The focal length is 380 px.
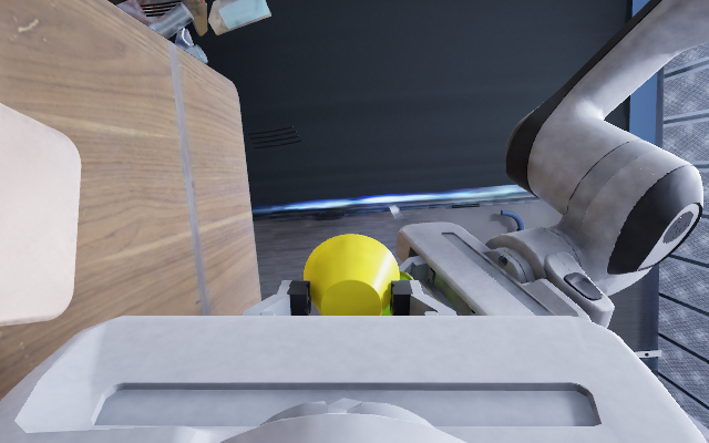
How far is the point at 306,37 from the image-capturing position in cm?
168.0

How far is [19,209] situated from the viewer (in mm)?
175

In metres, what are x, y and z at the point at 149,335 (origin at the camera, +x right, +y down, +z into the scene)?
(-0.074, 0.041, 0.136)

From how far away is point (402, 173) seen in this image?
68.38 inches

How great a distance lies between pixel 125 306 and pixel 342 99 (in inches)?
59.31

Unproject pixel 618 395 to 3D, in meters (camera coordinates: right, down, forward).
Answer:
(0.077, 0.051, 0.110)

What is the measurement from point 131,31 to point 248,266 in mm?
378

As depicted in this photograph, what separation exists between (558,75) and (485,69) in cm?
31.5

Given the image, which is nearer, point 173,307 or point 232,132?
point 173,307

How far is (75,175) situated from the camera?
21.1 centimetres

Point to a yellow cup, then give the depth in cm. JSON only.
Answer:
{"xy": [349, 260], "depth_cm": 18.8}

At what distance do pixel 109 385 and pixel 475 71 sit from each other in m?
1.826

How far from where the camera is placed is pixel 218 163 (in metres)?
0.539

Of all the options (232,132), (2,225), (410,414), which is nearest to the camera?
(410,414)

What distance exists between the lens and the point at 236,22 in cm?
137.2

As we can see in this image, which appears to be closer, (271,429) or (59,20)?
(271,429)

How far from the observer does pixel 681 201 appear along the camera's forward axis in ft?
0.988

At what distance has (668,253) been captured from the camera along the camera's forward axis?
0.344 meters
